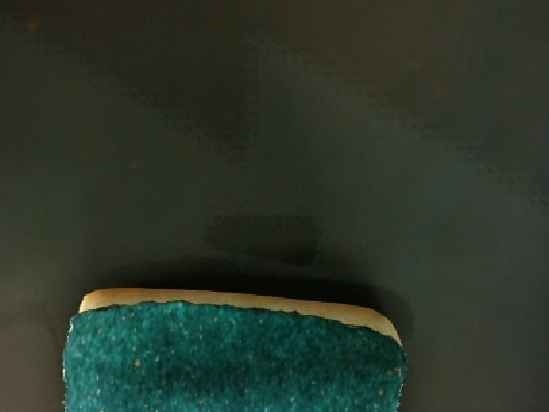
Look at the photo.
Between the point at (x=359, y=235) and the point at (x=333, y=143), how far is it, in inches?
Close to 0.7 in.
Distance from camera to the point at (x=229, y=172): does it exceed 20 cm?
nope
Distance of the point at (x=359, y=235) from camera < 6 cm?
nope
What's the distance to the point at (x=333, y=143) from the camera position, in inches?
Depth: 5.6 in.
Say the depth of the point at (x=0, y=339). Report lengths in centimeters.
13.7 cm or so.
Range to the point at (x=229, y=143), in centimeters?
The point at (x=229, y=143) sits about 14.2 cm away.
